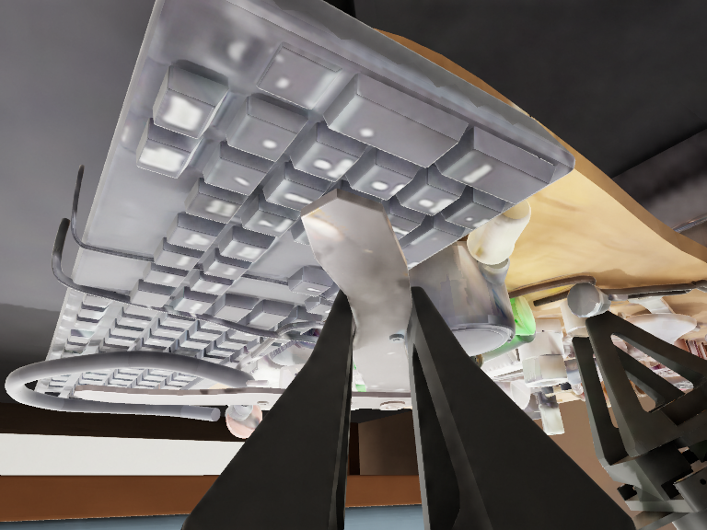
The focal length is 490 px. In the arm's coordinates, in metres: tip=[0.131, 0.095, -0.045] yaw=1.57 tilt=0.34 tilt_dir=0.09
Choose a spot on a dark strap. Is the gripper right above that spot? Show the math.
Dark strap: at (598, 301)
Where the gripper would land: (373, 194)
Offset right in the picture ≈ 0.129 m
Offset up in the picture ≈ -0.127 m
Picture right, in the arm's axes = (cos(yaw), sin(yaw)) = (cos(1.57), sin(1.57)) = (0.001, 1.000)
Picture up, in the arm's axes = (-sin(yaw), cos(yaw)) = (-1.000, 0.001)
Move = offset right × picture right + offset up × picture up = 0.129 × (0.001, 1.000) + (-0.127) × (-1.000, 0.001) = (0.127, 0.129) m
New position = tip + move = (0.131, 0.095) + (0.127, 0.129) = (0.258, 0.224) m
Length of the move = √(0.127² + 0.129²) = 0.181 m
Lined up (within 0.02 m)? 0.181 ≥ 0.02, so no
